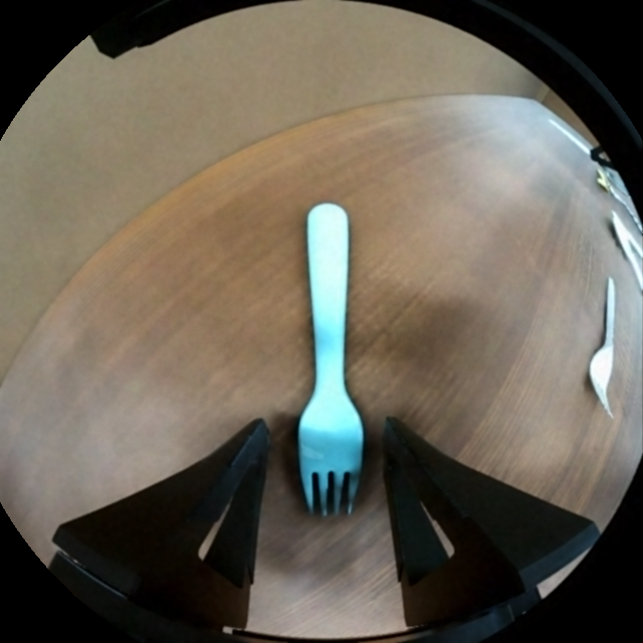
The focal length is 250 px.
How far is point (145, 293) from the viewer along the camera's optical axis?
0.408 ft

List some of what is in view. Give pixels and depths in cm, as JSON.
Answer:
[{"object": "white fork", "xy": [600, 361], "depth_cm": 10.2}, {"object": "light blue fork", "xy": [317, 448], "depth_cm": 8.8}]

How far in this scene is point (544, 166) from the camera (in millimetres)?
195

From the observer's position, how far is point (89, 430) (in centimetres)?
9.5

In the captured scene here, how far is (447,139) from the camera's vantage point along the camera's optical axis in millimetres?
187

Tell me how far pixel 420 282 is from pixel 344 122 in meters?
0.183

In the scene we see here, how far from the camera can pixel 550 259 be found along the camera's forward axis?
13.7 centimetres

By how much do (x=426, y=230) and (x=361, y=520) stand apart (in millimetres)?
159

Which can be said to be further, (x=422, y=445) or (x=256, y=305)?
(x=256, y=305)

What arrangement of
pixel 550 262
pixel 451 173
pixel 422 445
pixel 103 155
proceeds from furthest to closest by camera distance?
pixel 451 173 > pixel 550 262 > pixel 103 155 > pixel 422 445

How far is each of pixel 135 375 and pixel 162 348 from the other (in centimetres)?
2.3

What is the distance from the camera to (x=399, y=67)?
0.173 meters

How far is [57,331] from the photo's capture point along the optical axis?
115 millimetres

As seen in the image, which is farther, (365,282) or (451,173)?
(451,173)

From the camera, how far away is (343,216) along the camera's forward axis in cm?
13.1

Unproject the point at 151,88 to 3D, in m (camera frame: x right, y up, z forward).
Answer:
(-0.103, 0.141, 0.082)

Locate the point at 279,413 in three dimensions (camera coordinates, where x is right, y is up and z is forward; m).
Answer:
(-0.018, -0.040, 0.104)

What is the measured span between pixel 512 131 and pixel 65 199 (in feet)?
1.693
